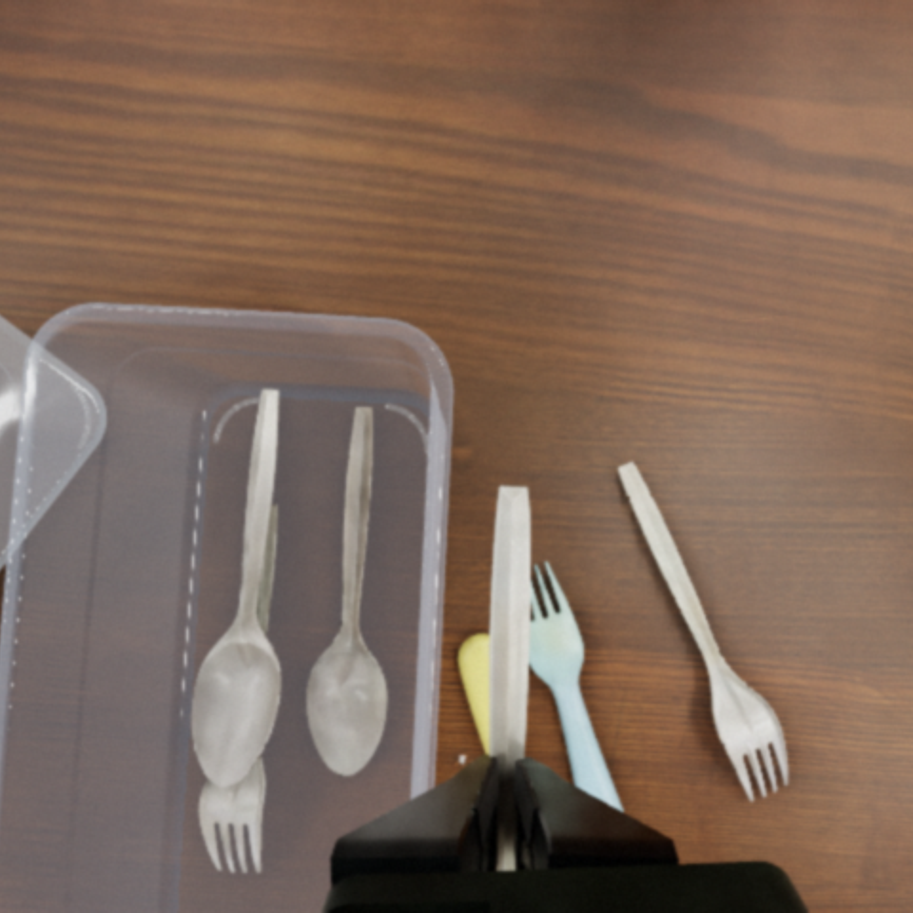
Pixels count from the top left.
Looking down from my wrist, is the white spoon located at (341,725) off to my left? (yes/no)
Yes.
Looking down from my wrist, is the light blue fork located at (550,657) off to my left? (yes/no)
No.
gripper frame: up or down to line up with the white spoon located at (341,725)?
down
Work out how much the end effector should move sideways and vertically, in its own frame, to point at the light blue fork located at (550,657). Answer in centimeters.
right: 1.9; down: 1.1
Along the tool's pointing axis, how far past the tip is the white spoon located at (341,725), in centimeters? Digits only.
9.8
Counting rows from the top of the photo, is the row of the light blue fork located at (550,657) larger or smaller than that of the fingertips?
Smaller.
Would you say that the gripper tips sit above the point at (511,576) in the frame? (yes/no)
No.
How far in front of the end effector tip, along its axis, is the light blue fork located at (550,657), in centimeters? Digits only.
10.7
